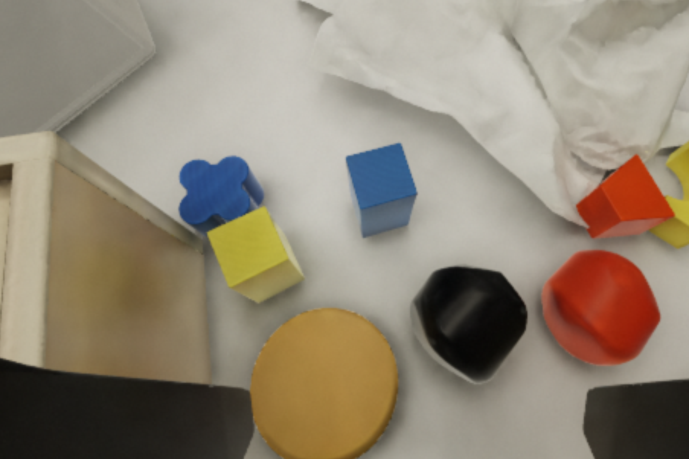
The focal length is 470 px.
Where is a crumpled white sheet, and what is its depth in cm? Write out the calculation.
Location: (598, 46)
Endpoints: (514, 27), (682, 87)
Apparent span = sqrt((682 - 514)**2 + (87 - 27)**2) = 178 px
Actual span ~ 11.0 cm
Depth = focal length * actual span / apparent span = 470 * 11.0 / 178 = 29.0 cm
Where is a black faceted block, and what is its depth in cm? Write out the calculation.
Location: (467, 330)
Endpoints: (423, 285), (513, 347)
Apparent span = sqrt((513 - 423)**2 + (347 - 285)**2) = 109 px
Actual span ~ 5.4 cm
Depth = focal length * actual span / apparent span = 470 * 5.4 / 109 = 23.3 cm
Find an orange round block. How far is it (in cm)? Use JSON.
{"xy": [343, 394], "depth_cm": 23.8}
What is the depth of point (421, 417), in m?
0.253
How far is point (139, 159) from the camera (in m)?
0.292
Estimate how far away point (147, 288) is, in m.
0.192
